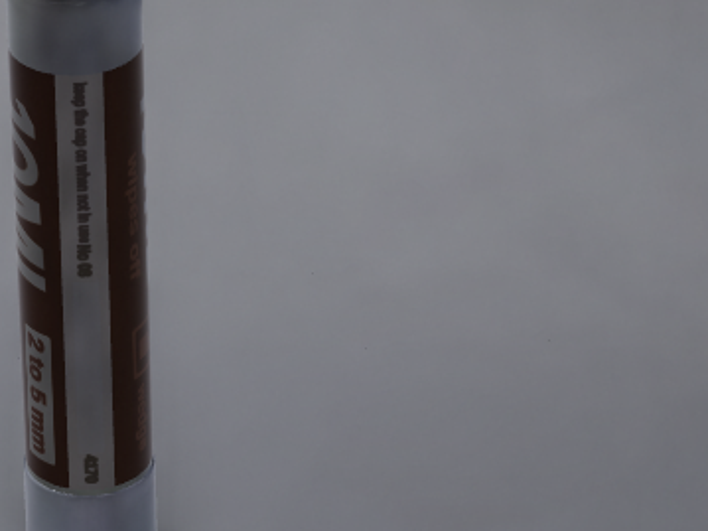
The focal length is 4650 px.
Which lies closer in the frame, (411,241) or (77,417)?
(77,417)

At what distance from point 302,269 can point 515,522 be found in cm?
7.0

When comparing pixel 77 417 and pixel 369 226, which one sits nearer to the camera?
pixel 77 417

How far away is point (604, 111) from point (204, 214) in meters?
0.069

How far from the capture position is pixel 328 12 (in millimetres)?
760

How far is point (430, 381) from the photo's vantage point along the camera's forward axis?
0.672 metres

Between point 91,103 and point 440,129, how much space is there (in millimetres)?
151

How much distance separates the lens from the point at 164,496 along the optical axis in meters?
0.648

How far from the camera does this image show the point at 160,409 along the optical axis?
26.20 inches

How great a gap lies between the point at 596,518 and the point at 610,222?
0.249 feet

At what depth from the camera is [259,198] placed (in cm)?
71.3

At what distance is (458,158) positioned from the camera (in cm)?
72.2

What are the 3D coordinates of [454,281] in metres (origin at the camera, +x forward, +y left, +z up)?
(0.694, -0.015, -0.002)

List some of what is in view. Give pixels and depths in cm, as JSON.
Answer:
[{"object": "marker", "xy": [73, 200], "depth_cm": 59.4}]

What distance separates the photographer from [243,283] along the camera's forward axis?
0.693 metres

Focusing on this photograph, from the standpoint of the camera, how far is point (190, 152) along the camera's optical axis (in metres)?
0.724

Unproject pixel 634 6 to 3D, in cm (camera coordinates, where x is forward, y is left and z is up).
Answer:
(76.2, -4.6, 4.2)

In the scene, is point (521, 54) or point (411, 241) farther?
point (521, 54)
